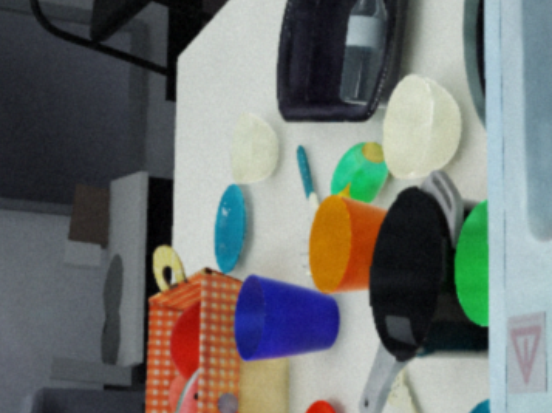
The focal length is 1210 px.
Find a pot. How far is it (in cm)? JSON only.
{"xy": [399, 276], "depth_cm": 87.7}
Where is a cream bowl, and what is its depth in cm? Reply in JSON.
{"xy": [418, 104], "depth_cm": 97.6}
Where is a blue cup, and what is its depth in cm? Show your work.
Pixel: (274, 328)
Edges: (235, 317), (340, 317)
Span in pixels = 340 − 235 = 105 px
True span ≈ 10.1 cm
Depth = focal length × true span ÷ span in pixels = 1210 × 10.1 ÷ 105 = 116.4 cm
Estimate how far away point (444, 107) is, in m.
0.916
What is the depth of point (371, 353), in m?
1.039
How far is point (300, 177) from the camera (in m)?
1.225
